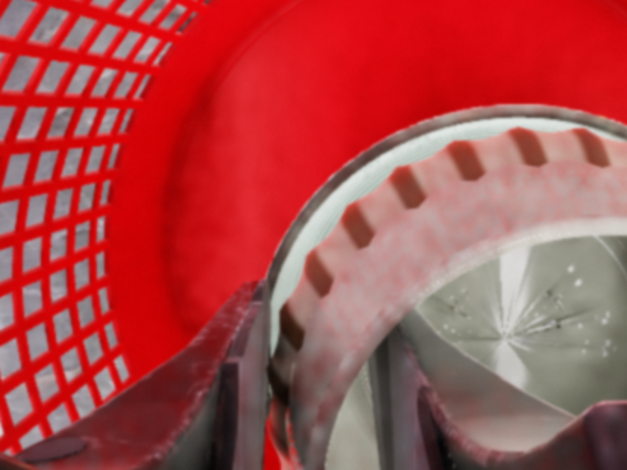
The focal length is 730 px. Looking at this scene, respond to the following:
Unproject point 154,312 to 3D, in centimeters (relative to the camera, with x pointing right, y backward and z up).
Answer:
(-4.6, -22.0, -2.2)

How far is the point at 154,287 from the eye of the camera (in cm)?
22.2

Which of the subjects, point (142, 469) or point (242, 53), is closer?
point (142, 469)

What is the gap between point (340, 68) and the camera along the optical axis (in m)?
0.211

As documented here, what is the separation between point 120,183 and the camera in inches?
7.67

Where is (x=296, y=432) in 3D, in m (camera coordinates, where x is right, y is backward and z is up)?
(-0.003, -0.123, -0.033)

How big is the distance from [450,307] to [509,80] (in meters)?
0.075

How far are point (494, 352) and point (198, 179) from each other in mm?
103

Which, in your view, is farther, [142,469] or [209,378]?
[209,378]

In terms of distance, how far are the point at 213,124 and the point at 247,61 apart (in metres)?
0.021

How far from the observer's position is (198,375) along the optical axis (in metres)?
0.096

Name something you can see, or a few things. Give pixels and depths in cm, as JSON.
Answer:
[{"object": "red trash bin", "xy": [310, 82], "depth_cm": 21.3}]

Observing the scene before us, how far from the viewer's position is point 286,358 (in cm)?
13.4

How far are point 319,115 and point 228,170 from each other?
0.104ft

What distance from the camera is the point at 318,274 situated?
0.129m

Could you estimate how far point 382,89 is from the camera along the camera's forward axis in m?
0.211

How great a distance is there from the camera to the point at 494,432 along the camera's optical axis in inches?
2.74

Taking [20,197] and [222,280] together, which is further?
[222,280]
